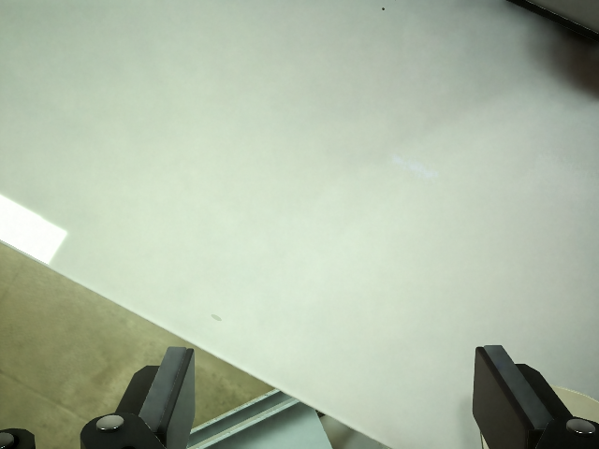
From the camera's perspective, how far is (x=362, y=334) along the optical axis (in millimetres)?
310

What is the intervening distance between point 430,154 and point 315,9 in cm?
11.1

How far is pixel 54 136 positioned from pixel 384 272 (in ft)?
0.645

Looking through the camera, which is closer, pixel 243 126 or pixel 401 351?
pixel 401 351

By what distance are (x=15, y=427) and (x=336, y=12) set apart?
1.034 m

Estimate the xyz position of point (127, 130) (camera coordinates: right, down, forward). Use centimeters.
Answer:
(-9.6, -5.3, 32.8)

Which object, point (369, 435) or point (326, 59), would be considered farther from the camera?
point (326, 59)

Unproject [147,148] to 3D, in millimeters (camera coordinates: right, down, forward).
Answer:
(-84, -42, 326)

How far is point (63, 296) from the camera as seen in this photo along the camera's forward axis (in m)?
1.129

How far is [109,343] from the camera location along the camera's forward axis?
111.4cm

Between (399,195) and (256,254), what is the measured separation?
3.37 inches

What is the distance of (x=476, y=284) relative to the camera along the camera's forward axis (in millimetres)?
318

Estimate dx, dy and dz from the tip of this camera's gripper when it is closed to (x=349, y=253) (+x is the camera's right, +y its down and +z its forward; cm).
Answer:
(1.8, -2.4, 15.2)

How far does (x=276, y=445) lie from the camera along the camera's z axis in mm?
690

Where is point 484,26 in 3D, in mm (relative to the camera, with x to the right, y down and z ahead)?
(111, -119, 352)

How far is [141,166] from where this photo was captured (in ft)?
1.064

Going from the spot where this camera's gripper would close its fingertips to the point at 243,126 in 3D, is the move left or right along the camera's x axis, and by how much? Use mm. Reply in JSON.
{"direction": "left", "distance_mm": 41}

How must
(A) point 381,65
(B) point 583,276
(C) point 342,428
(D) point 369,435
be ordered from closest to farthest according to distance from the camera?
(D) point 369,435 → (B) point 583,276 → (A) point 381,65 → (C) point 342,428

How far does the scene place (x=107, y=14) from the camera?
1.124 feet

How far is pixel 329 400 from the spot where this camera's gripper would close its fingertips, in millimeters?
145

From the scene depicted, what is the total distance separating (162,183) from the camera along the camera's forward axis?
1.058 ft

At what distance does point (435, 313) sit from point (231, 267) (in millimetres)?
112

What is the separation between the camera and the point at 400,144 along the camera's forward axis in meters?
0.334

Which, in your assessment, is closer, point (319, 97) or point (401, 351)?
point (401, 351)

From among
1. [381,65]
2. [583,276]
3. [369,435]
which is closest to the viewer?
[369,435]

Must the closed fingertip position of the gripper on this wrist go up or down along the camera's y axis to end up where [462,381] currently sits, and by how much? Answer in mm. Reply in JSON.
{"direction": "down", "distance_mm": 43}

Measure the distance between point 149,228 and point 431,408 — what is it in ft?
0.579
